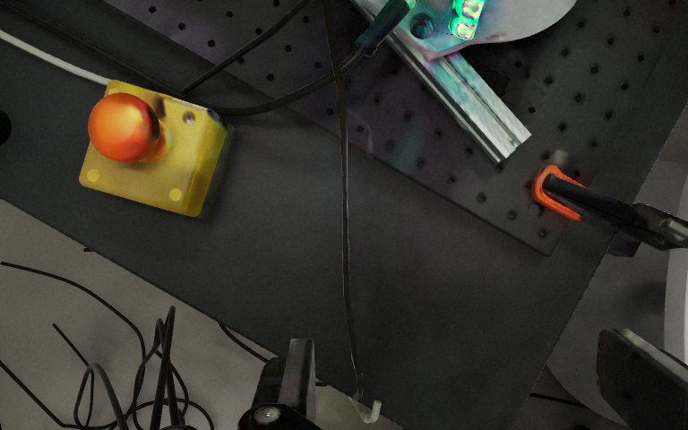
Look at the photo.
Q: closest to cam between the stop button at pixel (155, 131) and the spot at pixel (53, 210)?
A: The stop button at pixel (155, 131).
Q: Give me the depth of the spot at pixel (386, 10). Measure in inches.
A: 11.7 in.
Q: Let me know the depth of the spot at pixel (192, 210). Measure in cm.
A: 32.5 cm.
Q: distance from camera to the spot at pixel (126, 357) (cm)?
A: 109.1 cm.
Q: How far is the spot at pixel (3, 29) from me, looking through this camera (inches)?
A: 14.7 in.
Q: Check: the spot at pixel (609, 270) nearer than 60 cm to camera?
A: No.
